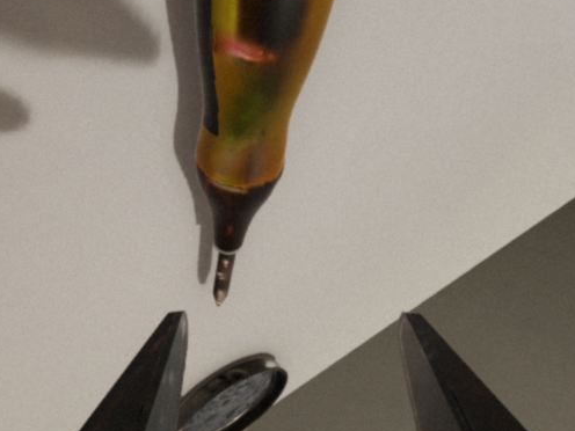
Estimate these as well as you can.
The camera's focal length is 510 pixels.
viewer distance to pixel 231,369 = 242 millimeters
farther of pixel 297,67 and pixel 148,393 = pixel 297,67
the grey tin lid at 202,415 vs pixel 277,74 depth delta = 155 millimeters
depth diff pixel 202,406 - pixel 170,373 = 159 millimeters
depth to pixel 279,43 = 97 millimeters
